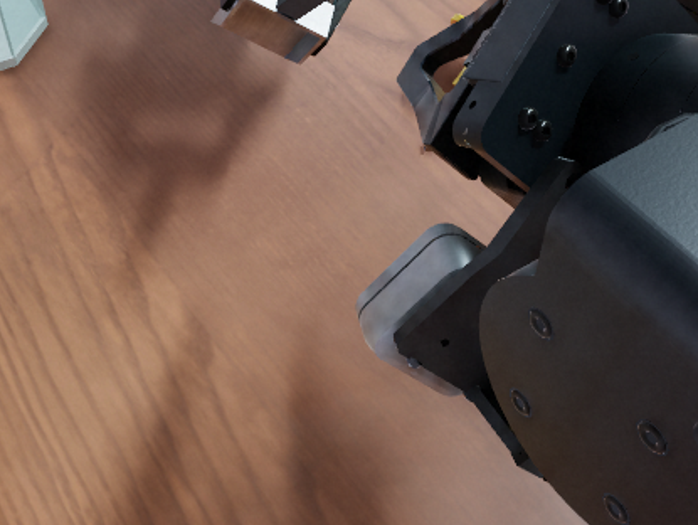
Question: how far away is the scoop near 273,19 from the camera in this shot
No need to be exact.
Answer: 46 cm

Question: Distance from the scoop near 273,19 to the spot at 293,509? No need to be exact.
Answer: 23 cm

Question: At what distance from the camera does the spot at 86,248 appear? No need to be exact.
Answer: 48 cm

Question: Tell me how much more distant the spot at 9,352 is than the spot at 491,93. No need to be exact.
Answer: 19 cm

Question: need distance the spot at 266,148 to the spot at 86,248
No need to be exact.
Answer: 12 cm

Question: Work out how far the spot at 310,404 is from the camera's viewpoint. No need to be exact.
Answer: 42 cm

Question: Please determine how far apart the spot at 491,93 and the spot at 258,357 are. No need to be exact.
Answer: 23 cm

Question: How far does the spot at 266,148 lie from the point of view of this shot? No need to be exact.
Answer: 53 cm

